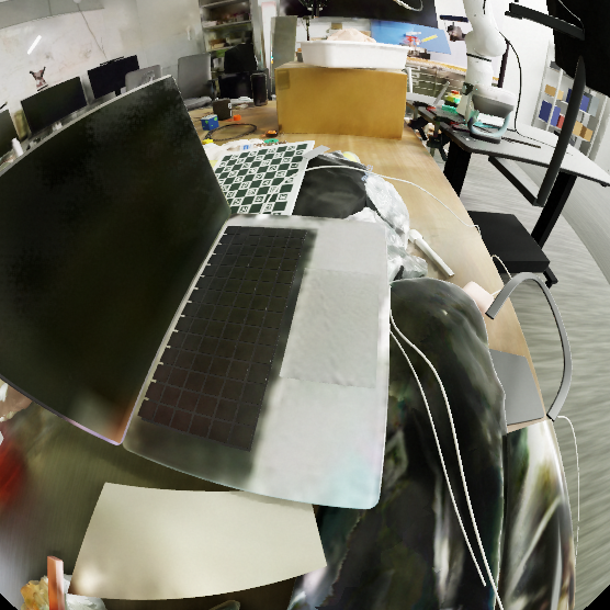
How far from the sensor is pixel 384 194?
50.1cm

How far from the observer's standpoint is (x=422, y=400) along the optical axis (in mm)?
270

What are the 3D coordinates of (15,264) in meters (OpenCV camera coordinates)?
(-0.192, -0.024, 0.126)

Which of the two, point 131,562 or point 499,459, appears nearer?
point 131,562

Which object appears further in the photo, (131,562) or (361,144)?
(361,144)

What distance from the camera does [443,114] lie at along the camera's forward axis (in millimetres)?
938

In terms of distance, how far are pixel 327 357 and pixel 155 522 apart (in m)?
0.23

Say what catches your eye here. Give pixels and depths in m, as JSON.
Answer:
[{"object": "paper", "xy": [168, 553], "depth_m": 0.175}, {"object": "white plastic box", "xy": [349, 48], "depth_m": 0.658}, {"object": "laptop", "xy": [202, 383], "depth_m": 0.251}]

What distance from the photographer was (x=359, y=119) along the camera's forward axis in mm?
889

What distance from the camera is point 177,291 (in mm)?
301

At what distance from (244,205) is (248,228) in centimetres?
8.5

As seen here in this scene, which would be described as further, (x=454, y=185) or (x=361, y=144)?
(x=454, y=185)

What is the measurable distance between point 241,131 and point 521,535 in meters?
1.36

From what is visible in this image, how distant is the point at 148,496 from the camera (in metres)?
0.21

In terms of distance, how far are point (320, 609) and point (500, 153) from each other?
1.13m

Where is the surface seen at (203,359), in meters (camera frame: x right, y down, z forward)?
(-0.097, 0.053, 0.267)

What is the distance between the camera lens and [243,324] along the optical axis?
292 mm

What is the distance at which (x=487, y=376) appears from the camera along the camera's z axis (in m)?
0.30
